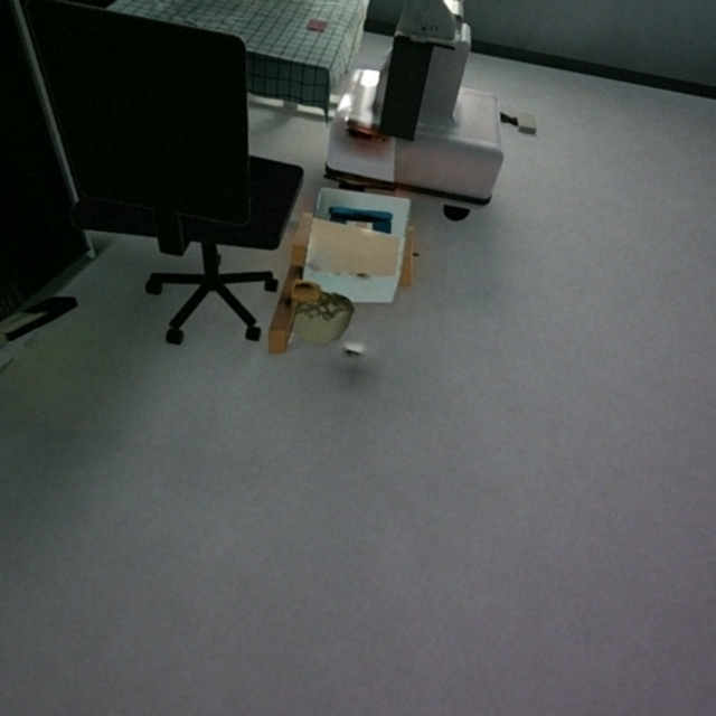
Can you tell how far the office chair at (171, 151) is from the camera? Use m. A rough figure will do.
Roughly 1.2 m
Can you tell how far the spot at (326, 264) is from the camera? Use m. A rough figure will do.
Roughly 1.8 m
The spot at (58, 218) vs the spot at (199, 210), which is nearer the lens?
The spot at (199, 210)
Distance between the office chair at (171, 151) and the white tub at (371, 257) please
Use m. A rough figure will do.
Roughly 0.8 m
